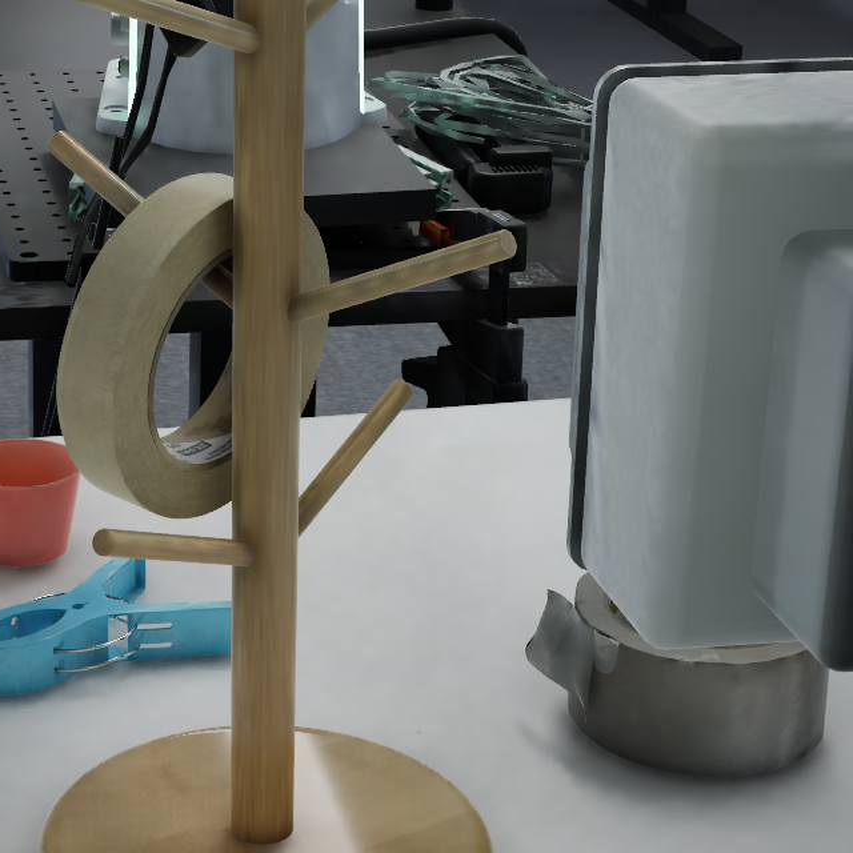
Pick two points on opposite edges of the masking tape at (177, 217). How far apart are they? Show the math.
Physical span: about 10.2 cm
Edge pixels: (144, 199), (144, 508)
Apparent span = 508 - 199 = 309 px
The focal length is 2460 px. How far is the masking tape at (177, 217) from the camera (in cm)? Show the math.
Depth = focal length * physical span / apparent span = 2460 * 10.2 / 309 = 81.2 cm
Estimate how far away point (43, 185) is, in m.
1.57
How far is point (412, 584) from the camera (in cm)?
110.4
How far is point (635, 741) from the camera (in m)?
0.95
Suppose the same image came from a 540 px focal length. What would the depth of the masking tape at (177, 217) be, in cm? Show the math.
Depth = focal length * physical span / apparent span = 540 * 10.2 / 309 = 17.8 cm
